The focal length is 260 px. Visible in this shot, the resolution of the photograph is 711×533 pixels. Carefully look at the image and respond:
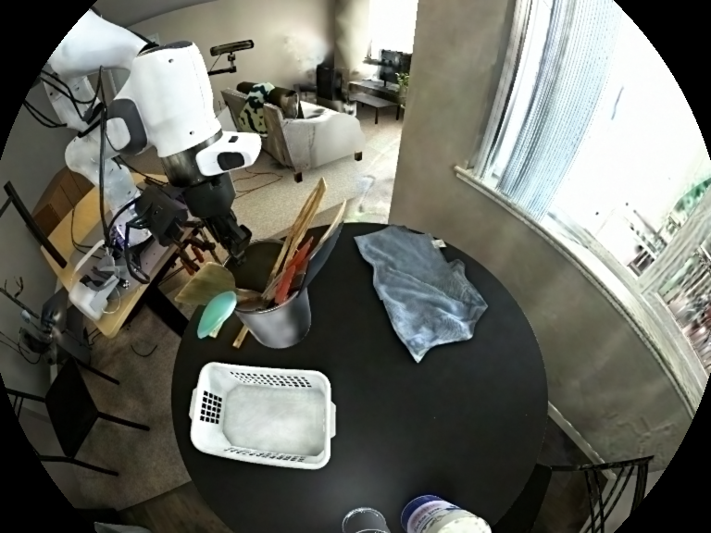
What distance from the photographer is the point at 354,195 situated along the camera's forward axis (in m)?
2.245

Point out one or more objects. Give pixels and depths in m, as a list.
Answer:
- black chair (539, 475): 0.556 m
- small red spatula (296, 261): 0.351 m
- white basket (306, 416): 0.501 m
- black turner (322, 252): 0.264 m
- blue gray cloth (436, 316): 0.663 m

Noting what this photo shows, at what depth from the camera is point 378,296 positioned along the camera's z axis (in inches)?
28.11

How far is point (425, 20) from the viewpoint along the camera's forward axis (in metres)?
0.650

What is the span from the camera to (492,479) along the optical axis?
0.394m

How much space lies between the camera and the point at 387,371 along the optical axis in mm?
581

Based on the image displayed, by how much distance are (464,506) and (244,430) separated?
539mm

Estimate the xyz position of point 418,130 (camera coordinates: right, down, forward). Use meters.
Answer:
(0.290, -0.623, 1.029)

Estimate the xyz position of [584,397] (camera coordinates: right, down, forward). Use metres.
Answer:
(1.196, 0.684, 0.823)

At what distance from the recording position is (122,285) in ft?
1.708

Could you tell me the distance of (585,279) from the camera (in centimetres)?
69.5

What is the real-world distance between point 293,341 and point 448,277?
50.8 centimetres

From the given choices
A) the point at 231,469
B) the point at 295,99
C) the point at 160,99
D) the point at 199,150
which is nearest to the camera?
the point at 160,99

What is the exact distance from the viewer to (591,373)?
767mm

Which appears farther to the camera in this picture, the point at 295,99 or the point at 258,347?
the point at 295,99

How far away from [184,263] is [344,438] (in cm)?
72.7

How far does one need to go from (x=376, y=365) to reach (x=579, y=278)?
84.5 centimetres
